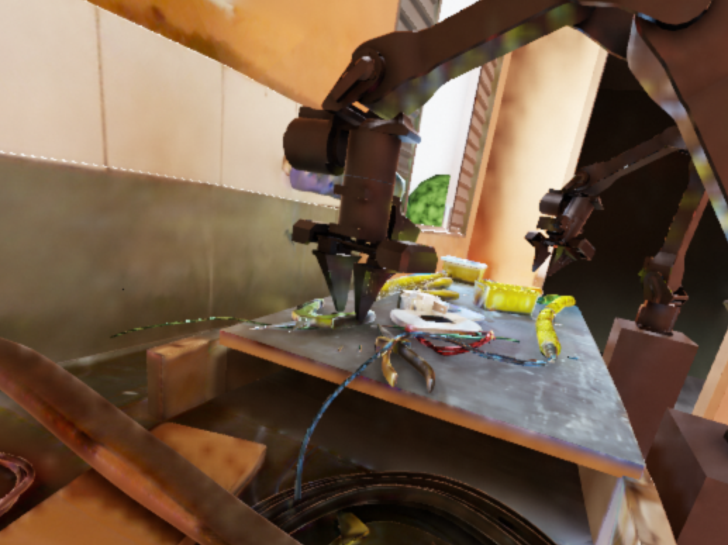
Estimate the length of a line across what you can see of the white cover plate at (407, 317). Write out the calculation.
True size ≈ 12.5 cm
Opposite edges: (391, 319), (480, 326)
Size in the image = √((480 - 391)² + (326 - 319)²) = 89 px
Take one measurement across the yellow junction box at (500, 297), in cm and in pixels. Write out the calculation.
True size ≈ 11.9 cm
Opposite edges: (473, 294), (536, 303)
Size in the image = √((536 - 473)² + (303 - 294)²) = 64 px
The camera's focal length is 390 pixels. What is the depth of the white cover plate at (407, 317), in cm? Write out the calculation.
Distance = focal length · true size / size in the image = 390 · 12.5 / 89 = 54.8 cm
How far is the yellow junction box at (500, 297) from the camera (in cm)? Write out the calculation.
Distance = focal length · true size / size in the image = 390 · 11.9 / 64 = 72.5 cm
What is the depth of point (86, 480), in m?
0.27
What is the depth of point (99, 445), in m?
0.26
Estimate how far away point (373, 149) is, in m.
0.40
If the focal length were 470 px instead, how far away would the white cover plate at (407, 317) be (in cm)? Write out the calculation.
Distance = focal length · true size / size in the image = 470 · 12.5 / 89 = 66.0 cm
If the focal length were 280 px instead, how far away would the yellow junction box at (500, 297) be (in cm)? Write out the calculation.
Distance = focal length · true size / size in the image = 280 · 11.9 / 64 = 52.1 cm
